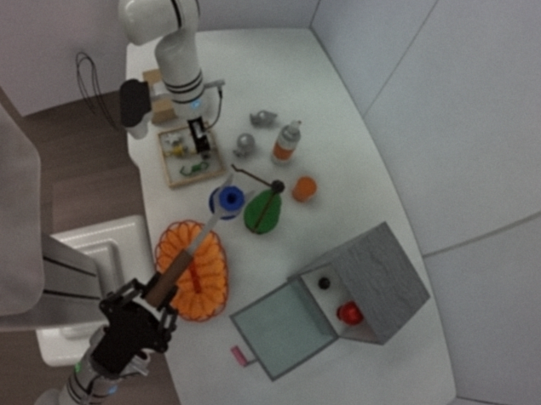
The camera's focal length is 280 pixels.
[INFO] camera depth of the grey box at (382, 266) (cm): 34
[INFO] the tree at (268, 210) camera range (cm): 44
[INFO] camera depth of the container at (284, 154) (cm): 56
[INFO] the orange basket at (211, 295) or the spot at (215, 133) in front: orange basket at (211, 295)
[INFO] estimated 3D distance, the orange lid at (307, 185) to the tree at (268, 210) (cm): 15
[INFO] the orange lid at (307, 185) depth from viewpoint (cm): 56
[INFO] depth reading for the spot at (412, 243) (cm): 61
